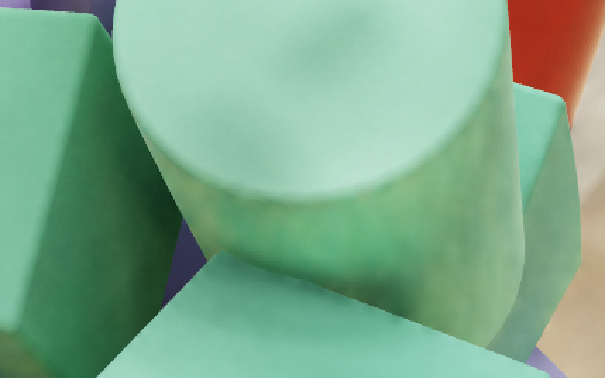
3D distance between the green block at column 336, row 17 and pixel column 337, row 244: 2.2 cm
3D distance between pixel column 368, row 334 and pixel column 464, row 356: 1.0 cm
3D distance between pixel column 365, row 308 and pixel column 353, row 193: 2.2 cm
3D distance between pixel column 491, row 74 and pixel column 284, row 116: 2.0 cm
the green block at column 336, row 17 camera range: 21.2 cm
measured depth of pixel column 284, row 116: 21.0 cm
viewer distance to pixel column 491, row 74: 20.9 cm
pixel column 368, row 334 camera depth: 22.2 cm
